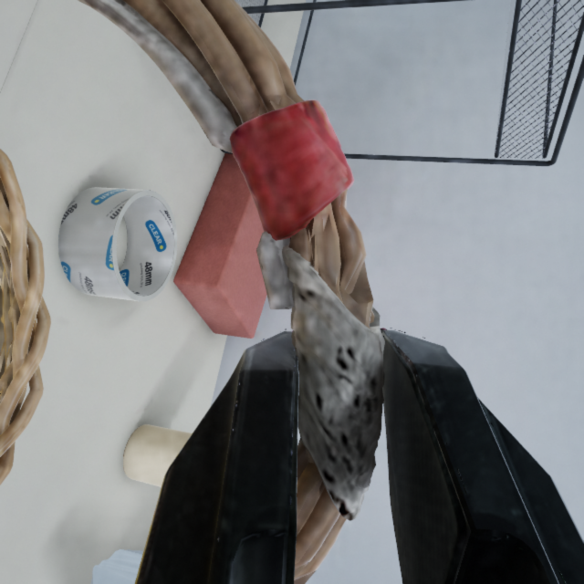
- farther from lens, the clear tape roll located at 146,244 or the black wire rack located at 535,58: clear tape roll
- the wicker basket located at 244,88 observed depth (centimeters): 8.0
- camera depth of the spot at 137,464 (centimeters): 48.3
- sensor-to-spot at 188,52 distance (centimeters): 8.4
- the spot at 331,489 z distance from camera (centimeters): 8.4
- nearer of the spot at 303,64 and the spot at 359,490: spot at 359,490
